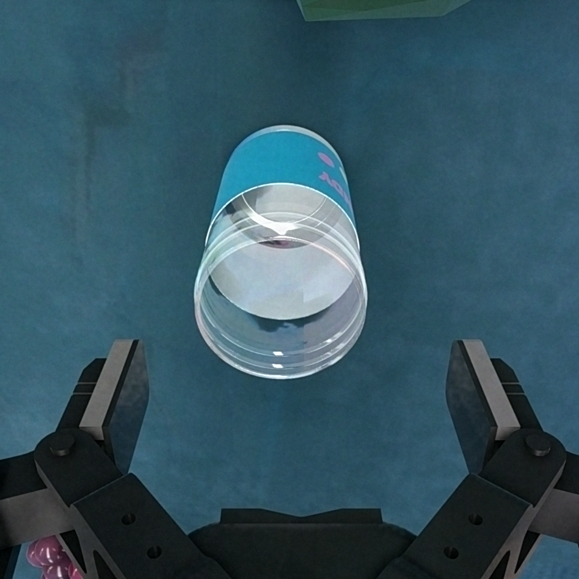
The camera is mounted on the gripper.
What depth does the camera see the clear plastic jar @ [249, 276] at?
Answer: 26.0 cm.
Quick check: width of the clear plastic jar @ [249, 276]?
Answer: 5.3 cm.
